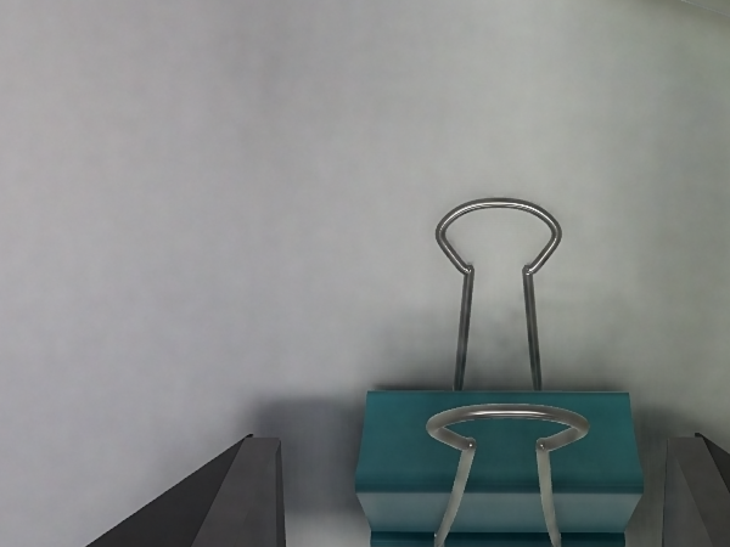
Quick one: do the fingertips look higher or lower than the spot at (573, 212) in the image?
In the image, the fingertips appear lower than the spot at (573, 212).

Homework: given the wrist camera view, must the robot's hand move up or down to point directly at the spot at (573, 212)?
For pointing at the spot at (573, 212), the required shift in the wrist image is up.

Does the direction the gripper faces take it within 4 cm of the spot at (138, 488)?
no

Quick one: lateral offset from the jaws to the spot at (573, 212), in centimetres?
Centering the tool tip on the spot at (573, 212) calls for a sideways translation of 1.9 cm to the right.

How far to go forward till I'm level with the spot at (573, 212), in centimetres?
For the fingertips to be even with the spot at (573, 212), the arm must advance 1.0 cm.

